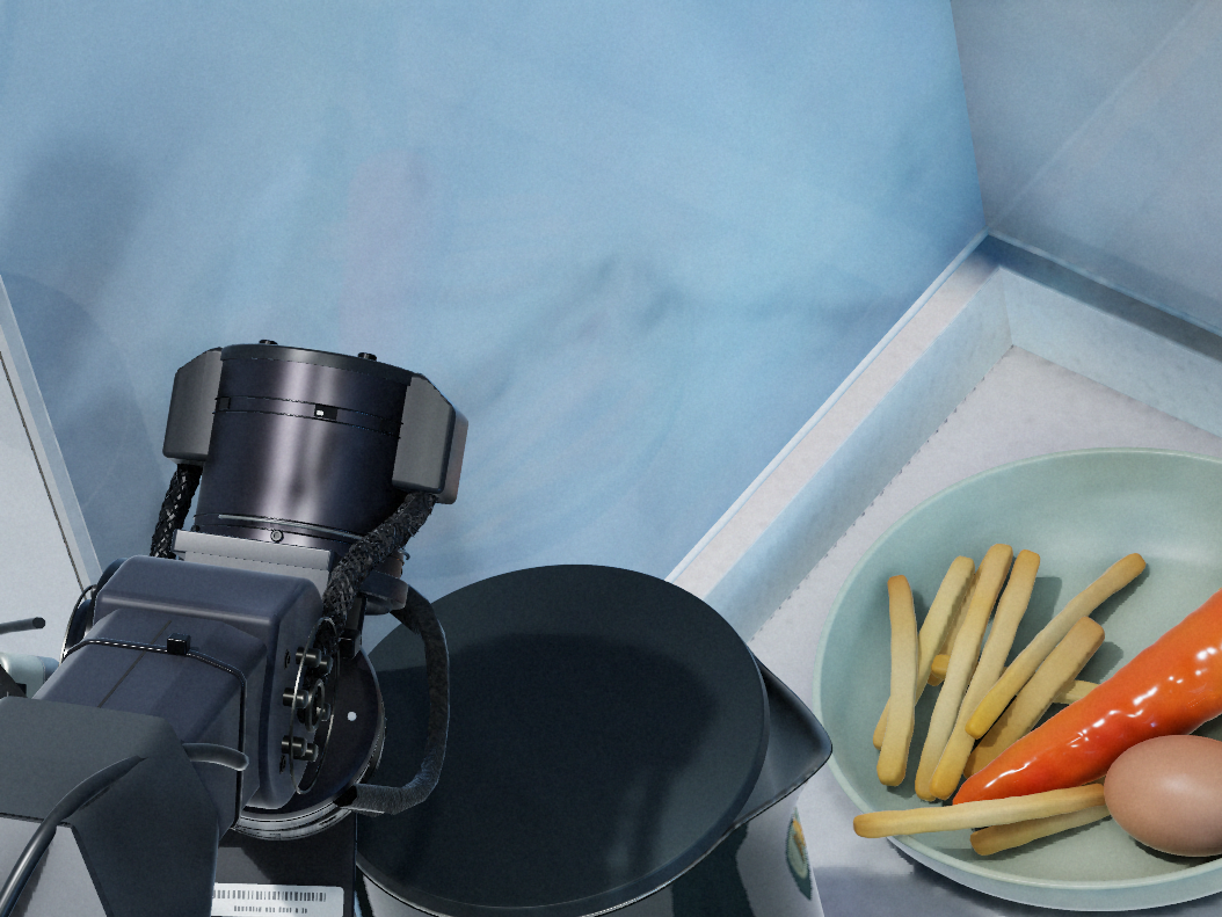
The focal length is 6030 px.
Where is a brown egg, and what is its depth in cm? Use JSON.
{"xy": [1185, 802], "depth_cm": 193.3}
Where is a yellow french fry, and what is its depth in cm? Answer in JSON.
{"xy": [865, 822], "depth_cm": 193.2}
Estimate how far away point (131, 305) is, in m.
1.709
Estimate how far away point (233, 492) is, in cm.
157.5
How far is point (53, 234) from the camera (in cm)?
166.6
